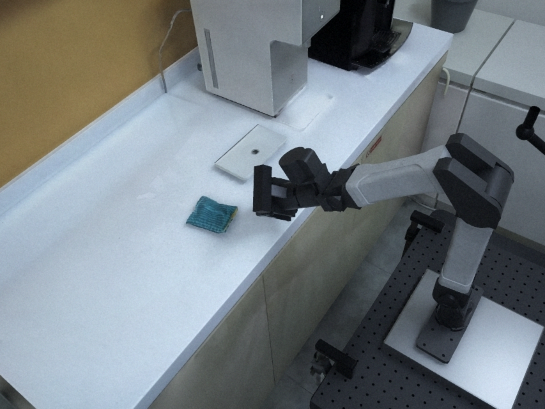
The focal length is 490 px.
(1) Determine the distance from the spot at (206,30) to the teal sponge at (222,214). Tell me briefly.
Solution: About 1.6 ft.
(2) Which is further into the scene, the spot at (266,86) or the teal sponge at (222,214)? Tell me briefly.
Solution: the spot at (266,86)
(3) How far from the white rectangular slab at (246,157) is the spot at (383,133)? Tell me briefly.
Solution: Approximately 1.5 ft.
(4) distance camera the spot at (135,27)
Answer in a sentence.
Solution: The depth is 4.3 ft.
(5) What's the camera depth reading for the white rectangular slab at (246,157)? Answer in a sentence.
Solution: It's 4.0 ft away.
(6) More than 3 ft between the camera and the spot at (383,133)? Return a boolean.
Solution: true
